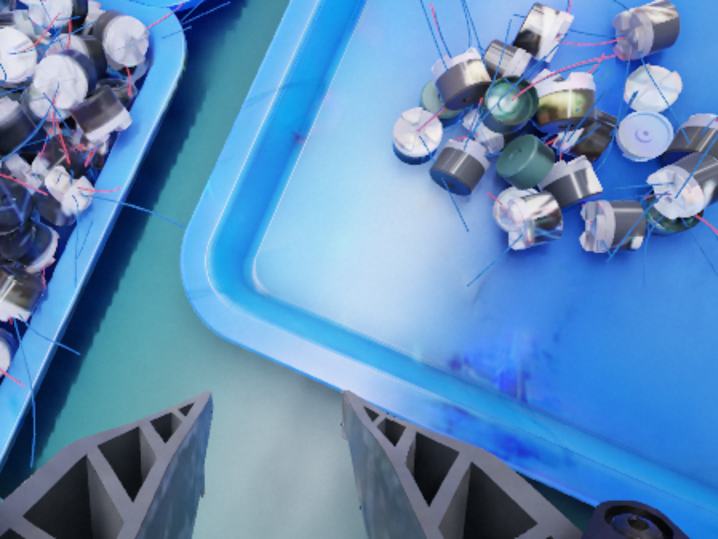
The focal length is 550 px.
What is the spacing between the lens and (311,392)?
0.768 feet

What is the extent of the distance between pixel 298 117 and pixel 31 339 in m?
0.148

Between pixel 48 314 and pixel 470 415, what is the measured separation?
16.9cm

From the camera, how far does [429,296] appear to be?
0.777 feet

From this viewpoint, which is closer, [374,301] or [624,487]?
[624,487]

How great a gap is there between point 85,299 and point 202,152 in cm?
8.9

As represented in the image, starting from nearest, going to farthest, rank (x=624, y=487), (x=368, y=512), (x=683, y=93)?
(x=368, y=512) < (x=624, y=487) < (x=683, y=93)

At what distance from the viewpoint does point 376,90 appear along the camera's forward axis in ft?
0.829

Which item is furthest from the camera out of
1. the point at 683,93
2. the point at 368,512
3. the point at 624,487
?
the point at 683,93

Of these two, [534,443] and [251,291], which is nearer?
[534,443]

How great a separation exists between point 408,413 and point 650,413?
0.095 m

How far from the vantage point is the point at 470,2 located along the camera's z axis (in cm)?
25.8

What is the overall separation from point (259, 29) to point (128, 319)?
153 mm

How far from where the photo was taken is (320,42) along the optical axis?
0.784ft

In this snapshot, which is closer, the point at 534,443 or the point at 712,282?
the point at 534,443

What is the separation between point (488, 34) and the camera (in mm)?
256

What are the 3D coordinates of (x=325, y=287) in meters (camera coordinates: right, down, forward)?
(-0.016, 0.007, 0.238)

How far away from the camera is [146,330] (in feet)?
0.786

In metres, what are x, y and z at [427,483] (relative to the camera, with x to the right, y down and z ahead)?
(0.011, 0.035, 0.093)

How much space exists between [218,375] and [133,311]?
0.050 metres

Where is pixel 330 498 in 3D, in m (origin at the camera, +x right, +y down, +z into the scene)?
(-0.013, 0.093, 0.227)

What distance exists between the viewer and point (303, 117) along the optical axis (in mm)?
245

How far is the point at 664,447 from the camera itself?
226 millimetres
